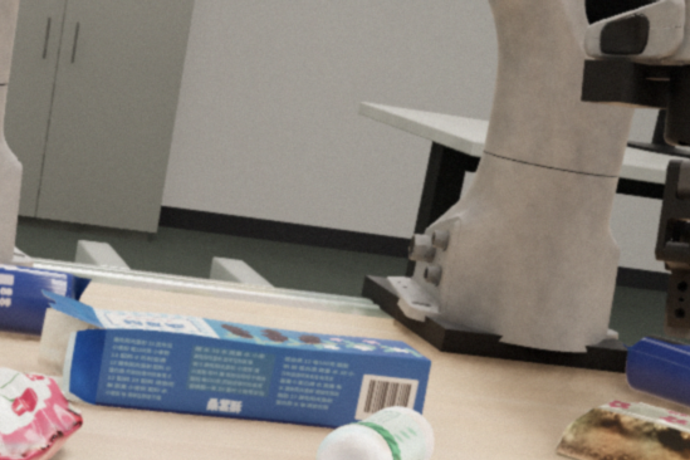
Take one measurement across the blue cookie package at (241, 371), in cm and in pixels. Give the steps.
True span ≈ 24.1 cm
Edges: (40, 343), (424, 398)
Apparent span = sqrt((424 - 40)^2 + (398 - 343)^2) = 388 px
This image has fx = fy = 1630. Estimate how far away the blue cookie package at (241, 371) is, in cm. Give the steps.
Depth = focal length * true span / apparent span = 1630 * 24.1 / 388 = 101.2 cm
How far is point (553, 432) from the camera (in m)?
1.091
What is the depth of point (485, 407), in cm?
113.1
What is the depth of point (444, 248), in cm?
134.4
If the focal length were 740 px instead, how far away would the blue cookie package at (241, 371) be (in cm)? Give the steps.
Depth = focal length * true span / apparent span = 740 * 24.1 / 388 = 46.0 cm
